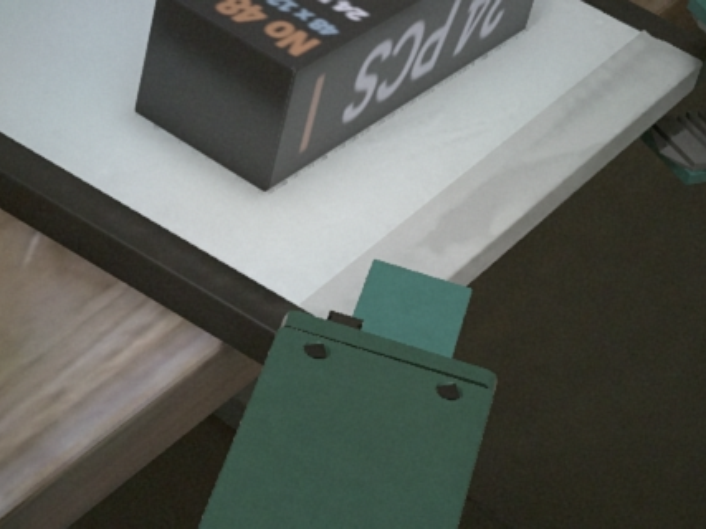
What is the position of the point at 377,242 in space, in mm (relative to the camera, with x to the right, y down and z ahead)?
(6, -6, 641)

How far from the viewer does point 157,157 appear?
65.1 cm

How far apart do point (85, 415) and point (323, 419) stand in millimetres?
130

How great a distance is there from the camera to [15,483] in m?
0.561

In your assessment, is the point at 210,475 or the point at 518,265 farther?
the point at 210,475

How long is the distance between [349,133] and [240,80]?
0.047 metres

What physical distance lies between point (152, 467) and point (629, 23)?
1150 millimetres

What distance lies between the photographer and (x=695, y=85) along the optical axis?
2.474 feet

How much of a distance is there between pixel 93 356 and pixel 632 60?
217 mm

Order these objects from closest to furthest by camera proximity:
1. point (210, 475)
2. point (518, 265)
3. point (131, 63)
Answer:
1. point (131, 63)
2. point (518, 265)
3. point (210, 475)

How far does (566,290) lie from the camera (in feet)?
5.706

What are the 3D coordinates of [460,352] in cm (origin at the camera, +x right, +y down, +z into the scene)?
(7.8, 6.4, 181.5)

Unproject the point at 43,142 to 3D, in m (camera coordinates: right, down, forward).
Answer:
(-0.080, -0.031, 0.645)

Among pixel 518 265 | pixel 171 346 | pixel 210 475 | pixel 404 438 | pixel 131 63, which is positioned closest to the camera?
pixel 404 438

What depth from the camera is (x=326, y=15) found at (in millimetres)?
648

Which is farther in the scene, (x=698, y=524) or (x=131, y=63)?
(x=698, y=524)

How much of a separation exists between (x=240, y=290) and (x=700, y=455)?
3.798ft

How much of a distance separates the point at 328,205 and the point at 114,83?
70 mm

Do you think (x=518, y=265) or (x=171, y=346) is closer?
(x=171, y=346)

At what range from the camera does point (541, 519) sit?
1.838 m

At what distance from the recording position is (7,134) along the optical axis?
2.115ft

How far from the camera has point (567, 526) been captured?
1.826 m

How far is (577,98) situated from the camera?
0.717 metres
